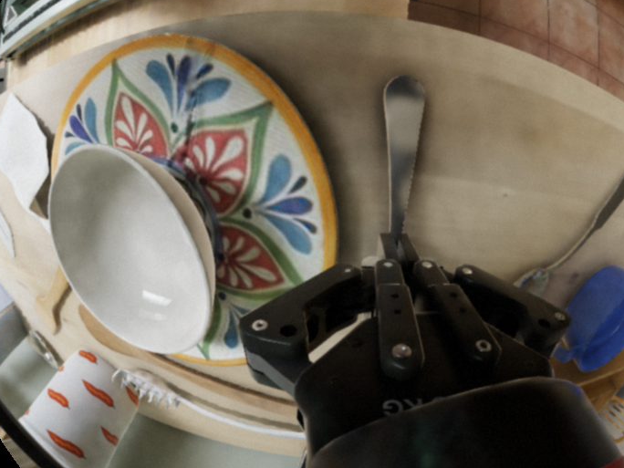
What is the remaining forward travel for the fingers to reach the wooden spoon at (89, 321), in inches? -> Approximately 0.4 in.
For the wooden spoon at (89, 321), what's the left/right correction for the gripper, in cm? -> Left 33.7 cm.
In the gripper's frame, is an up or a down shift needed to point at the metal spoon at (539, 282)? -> Down.
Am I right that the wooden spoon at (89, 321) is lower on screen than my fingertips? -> Yes.
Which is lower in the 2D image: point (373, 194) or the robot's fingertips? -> The robot's fingertips.
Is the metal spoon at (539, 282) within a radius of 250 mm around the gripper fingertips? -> Yes.
